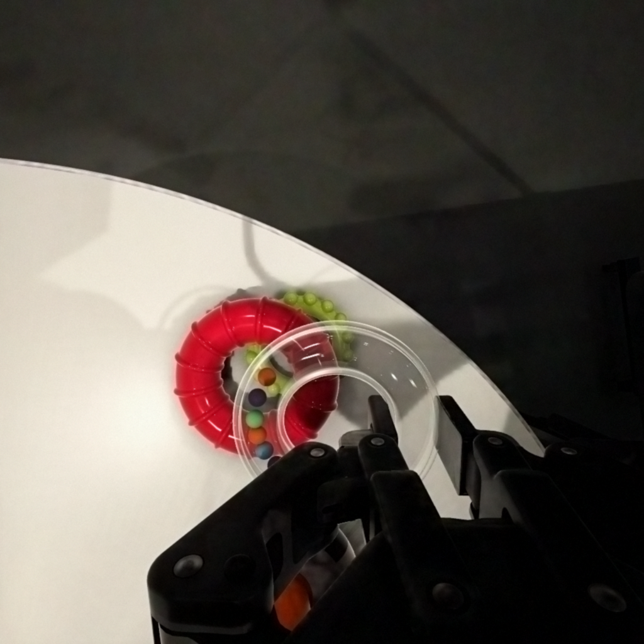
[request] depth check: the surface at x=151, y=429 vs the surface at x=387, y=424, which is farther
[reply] Of the surface at x=151, y=429 and the surface at x=387, y=424, the one with the larger depth is the surface at x=151, y=429.
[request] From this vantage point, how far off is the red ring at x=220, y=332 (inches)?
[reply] Along the camera's viewing axis, the red ring at x=220, y=332 is 8.4 inches out.
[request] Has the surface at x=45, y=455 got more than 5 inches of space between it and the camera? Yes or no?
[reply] Yes.
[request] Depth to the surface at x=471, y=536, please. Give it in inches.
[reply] The photo places the surface at x=471, y=536 at a depth of 3.4 inches.
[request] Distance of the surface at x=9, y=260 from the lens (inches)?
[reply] The estimated depth of the surface at x=9, y=260 from the camera is 9.0 inches.
